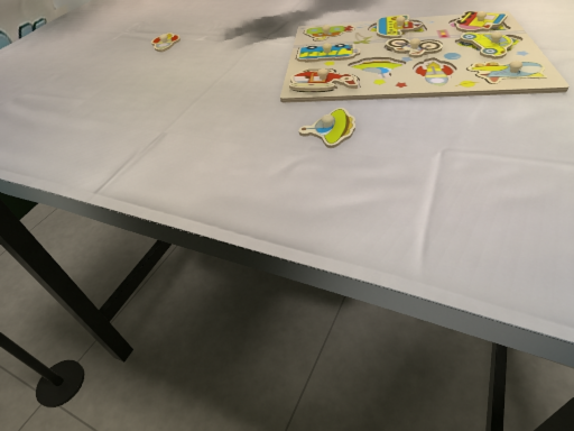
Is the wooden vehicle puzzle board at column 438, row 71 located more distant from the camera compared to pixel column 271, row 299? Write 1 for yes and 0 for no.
0

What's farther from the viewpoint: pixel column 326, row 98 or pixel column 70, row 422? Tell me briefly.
That's pixel column 70, row 422.

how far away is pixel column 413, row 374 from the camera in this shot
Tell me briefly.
Maybe 92.3 cm.

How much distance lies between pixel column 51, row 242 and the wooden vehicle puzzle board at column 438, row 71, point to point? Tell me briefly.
I get 143.1 cm.

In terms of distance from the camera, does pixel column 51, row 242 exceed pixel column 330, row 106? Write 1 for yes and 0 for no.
1

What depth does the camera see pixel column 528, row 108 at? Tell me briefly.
The depth is 37.3 cm.

